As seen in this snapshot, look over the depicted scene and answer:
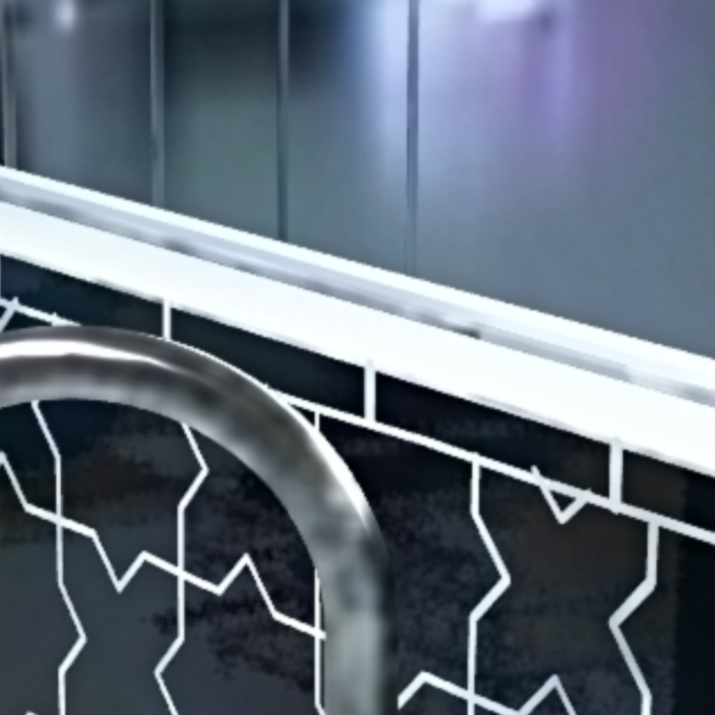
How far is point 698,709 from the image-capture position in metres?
1.255

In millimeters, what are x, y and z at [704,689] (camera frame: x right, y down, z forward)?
(128, 123, 1251)

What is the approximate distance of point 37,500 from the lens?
1641mm

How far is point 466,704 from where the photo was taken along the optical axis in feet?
4.507

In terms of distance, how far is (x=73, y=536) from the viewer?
1617 mm

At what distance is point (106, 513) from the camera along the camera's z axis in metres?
1.588

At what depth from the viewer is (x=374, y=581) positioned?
125.4 centimetres

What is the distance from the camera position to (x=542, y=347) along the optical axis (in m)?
1.415

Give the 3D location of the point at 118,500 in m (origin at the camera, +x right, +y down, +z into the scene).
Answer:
(-0.112, 0.067, 1.579)

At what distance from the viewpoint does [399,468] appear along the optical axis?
1392mm

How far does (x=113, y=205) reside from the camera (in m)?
1.763

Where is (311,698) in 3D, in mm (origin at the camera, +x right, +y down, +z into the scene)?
(-20, 148, 1466)
